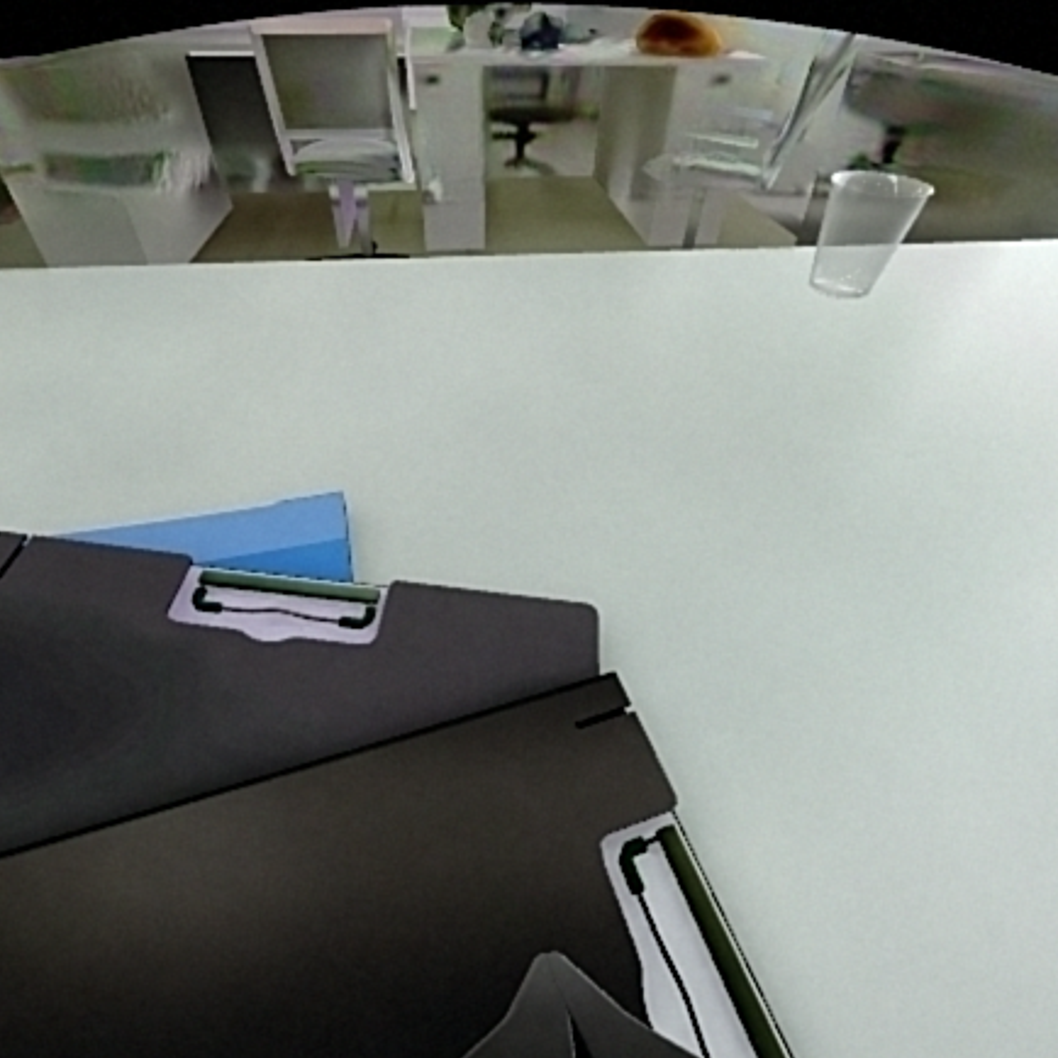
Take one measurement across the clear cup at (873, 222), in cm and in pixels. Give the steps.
Real span ≈ 13.2 cm
Endpoints: (856, 299), (885, 173)
Apparent span = √((885 − 856)² + (299 − 173)²) = 129 px
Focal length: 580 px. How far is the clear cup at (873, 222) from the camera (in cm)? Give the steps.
Depth = focal length × real span / apparent span = 580 × 13.2 / 129 = 59.3 cm
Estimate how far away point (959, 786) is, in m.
0.258
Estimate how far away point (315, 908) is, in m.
0.202
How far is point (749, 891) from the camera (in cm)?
22.8
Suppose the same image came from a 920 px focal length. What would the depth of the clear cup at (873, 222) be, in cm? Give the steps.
Depth = focal length × real span / apparent span = 920 × 13.2 / 129 = 94.1 cm
